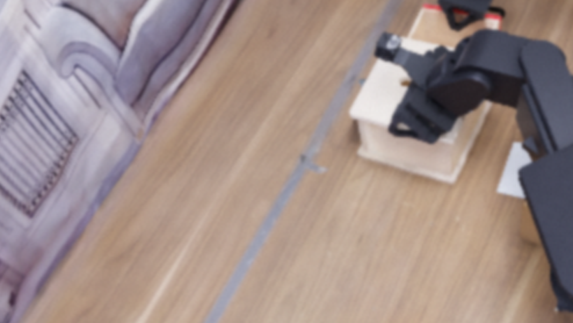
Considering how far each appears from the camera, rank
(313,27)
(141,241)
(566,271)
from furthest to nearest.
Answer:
(313,27)
(141,241)
(566,271)

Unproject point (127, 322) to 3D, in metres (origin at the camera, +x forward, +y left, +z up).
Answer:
(1.132, 0.232, -0.235)

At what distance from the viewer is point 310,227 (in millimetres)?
1165

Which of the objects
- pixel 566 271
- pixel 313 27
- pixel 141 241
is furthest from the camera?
pixel 313 27

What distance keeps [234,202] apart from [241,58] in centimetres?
29.0

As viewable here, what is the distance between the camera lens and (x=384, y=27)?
4.437ft

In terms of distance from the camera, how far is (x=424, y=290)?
1079 millimetres

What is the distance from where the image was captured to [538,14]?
1.30m

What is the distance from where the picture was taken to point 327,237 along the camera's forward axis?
1150 mm

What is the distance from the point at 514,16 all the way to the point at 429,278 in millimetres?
473

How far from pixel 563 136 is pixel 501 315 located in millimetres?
289

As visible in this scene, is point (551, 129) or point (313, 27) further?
point (313, 27)

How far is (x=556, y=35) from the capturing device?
1274 mm

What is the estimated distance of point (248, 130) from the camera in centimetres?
128.6

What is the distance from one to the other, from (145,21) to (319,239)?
42.5cm

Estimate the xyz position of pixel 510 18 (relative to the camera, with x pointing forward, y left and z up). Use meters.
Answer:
(1.311, -0.347, 0.223)

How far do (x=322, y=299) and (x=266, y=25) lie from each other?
536 millimetres

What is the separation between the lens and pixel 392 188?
117.6 centimetres

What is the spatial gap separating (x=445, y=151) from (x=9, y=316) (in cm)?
67.4

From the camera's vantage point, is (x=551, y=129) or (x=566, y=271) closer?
(x=566, y=271)

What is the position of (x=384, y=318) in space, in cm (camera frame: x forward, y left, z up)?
(106.7, -12.8, -20.9)

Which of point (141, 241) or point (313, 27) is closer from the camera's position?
point (141, 241)

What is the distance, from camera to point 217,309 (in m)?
1.12
